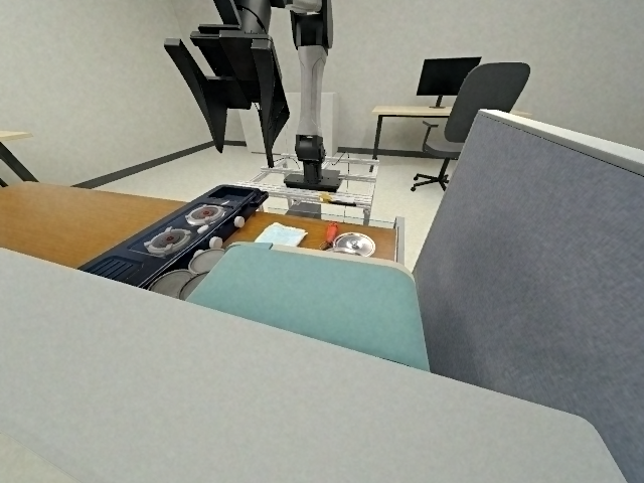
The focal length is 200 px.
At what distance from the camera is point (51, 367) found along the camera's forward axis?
0.231ft

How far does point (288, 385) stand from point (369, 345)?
81mm

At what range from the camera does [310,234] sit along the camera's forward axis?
0.482 m

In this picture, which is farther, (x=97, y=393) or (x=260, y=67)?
(x=260, y=67)

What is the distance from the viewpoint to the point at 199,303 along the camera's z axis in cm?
15.9

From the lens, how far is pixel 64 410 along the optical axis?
0.061 m

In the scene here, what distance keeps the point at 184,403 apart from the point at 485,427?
9.2 cm

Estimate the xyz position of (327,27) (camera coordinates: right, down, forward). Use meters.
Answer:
(0.013, -0.500, 0.456)

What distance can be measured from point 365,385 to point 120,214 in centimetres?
79.7

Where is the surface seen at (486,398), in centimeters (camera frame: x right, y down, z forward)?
(5.2, 5.0, 6.2)

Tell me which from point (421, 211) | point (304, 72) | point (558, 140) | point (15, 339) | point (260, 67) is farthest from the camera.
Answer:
point (421, 211)

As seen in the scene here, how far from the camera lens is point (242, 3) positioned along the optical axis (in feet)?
0.814

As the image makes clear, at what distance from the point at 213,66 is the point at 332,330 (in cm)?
36.4

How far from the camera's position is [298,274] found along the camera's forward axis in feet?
0.594

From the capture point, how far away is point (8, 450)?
70.2cm

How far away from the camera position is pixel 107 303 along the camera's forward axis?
0.091 metres

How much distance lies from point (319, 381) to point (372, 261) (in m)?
0.139

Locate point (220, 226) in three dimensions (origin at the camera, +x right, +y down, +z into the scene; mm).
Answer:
(-230, -33, 444)

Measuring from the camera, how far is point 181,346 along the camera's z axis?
7.6 centimetres

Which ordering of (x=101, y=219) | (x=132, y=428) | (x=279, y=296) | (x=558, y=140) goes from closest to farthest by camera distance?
(x=132, y=428) → (x=279, y=296) → (x=558, y=140) → (x=101, y=219)

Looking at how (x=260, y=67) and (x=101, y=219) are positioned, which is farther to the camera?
(x=101, y=219)

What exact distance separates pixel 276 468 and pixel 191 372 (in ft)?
0.132

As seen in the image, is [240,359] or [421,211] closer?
[240,359]
